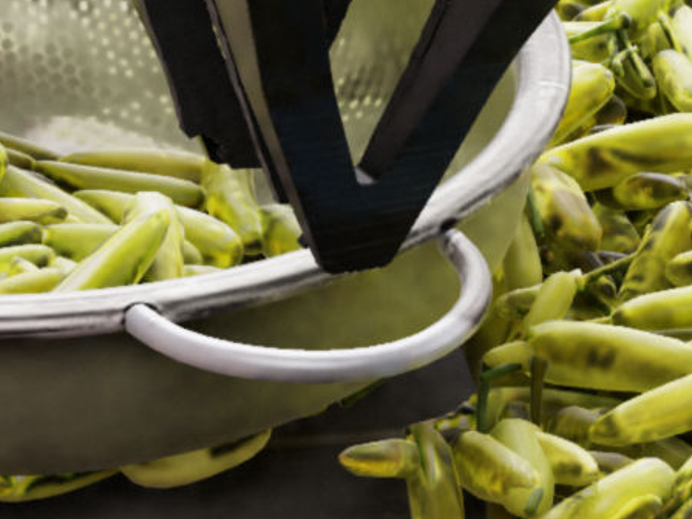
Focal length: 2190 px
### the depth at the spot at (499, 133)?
From where the picture was taken, the spot at (499, 133) is about 44.2 cm away.

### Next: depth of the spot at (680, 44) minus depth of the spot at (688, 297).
Along the optical axis, the spot at (680, 44) lies beyond the spot at (688, 297) by 9.2 cm.

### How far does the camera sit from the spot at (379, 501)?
The spot at (379, 501) sits 47.6 cm from the camera.

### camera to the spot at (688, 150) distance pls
The spot at (688, 150) lies at roughly 51.2 cm from the camera.

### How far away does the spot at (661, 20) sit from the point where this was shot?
The spot at (661, 20) is at a depth of 56.4 cm.

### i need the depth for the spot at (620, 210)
The spot at (620, 210) has a depth from the camera of 53.7 cm.

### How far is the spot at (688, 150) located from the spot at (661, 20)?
Measured in 3D, the distance from the spot at (688, 150) to the spot at (661, 20) is 6.3 cm.

